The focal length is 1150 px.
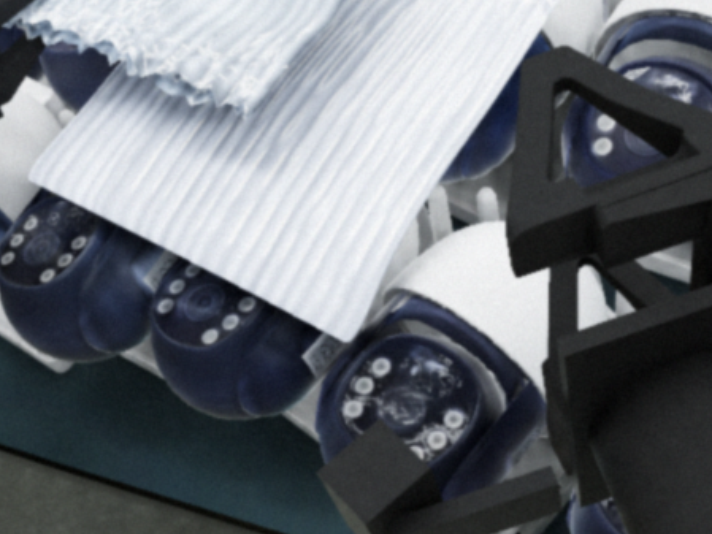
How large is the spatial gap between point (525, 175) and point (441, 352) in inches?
10.32

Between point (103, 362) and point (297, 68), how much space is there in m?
0.29

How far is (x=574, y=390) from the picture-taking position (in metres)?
0.31

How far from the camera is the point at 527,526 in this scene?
668 millimetres

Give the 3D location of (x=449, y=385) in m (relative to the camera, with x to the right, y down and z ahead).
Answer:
(0.045, 0.058, 0.559)

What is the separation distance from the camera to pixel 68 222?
0.66 metres

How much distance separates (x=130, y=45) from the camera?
562 mm

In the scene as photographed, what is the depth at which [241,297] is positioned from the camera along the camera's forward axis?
605 mm

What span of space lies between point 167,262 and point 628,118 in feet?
1.25

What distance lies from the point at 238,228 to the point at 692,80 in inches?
9.62

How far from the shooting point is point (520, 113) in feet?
1.10

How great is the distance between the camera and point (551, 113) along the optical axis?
334 mm

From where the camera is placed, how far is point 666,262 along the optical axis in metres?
0.74

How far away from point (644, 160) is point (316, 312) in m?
0.19

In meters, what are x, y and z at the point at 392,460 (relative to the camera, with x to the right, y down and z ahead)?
(0.010, 0.054, 0.319)

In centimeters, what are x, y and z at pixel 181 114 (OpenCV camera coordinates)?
(-9.4, -8.1, 62.3)

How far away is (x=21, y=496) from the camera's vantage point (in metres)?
1.67
